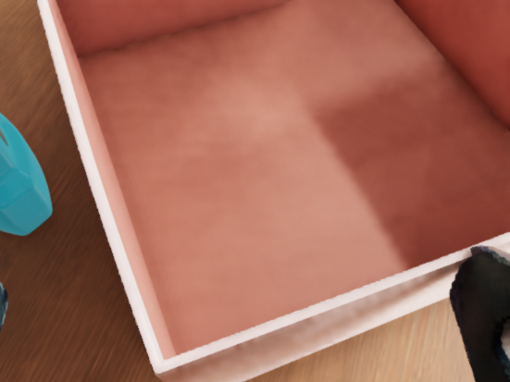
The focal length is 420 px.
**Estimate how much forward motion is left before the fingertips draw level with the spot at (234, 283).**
about 60 mm

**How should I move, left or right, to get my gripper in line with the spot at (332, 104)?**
right

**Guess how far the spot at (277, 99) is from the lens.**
about 216 mm

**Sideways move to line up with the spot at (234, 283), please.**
right by 5 mm

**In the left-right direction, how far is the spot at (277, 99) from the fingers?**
right by 29 mm

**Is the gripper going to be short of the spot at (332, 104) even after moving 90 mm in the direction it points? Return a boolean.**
true

